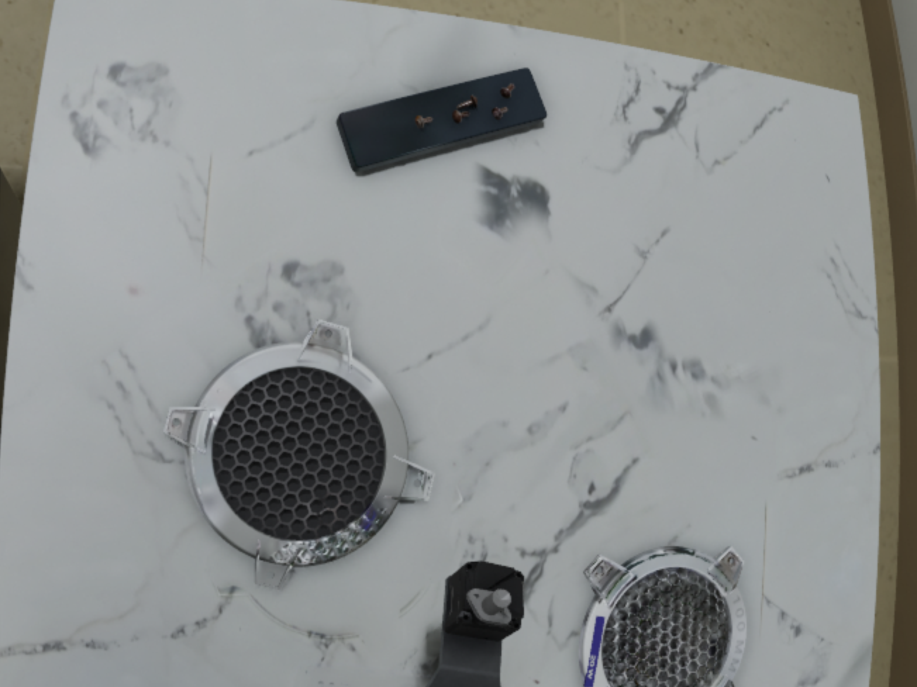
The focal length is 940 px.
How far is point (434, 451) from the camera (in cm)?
48.8
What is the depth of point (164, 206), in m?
0.483
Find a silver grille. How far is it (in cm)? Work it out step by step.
Location: (326, 432)
Edges: (243, 354), (350, 553)
Span in the image = √((350 - 243)² + (553 - 354)²) = 226 px
Real span ≈ 11.5 cm
Distance = focal length · real span / span in the image = 940 · 11.5 / 226 = 47.8 cm
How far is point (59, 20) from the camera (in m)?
0.490
